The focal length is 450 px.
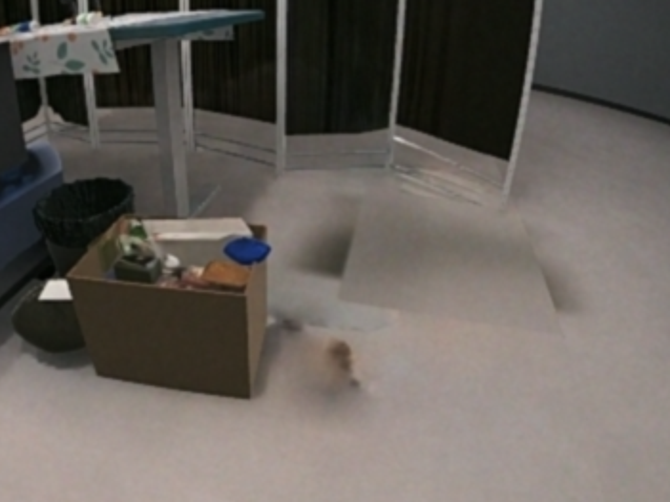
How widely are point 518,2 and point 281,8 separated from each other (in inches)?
33.79

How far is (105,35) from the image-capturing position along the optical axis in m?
0.79

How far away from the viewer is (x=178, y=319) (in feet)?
2.52

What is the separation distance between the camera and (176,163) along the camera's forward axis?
1300 millimetres

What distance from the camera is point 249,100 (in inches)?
70.03

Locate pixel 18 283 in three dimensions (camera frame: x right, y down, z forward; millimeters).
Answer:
(-768, 82, 916)

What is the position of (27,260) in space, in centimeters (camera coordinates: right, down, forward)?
(-79.3, 2.6, 99.0)

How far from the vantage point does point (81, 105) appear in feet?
6.48

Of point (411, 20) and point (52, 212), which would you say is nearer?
point (52, 212)

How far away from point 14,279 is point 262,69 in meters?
1.21

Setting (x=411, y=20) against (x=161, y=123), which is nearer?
(x=161, y=123)

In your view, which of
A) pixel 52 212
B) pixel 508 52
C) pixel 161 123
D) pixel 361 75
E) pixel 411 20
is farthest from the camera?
pixel 361 75

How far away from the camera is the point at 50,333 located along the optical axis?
0.81 m

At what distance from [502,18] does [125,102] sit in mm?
1710

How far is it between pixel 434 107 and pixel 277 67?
62.9 centimetres

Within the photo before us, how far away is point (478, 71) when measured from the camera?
155.2cm

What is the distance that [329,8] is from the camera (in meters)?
1.54
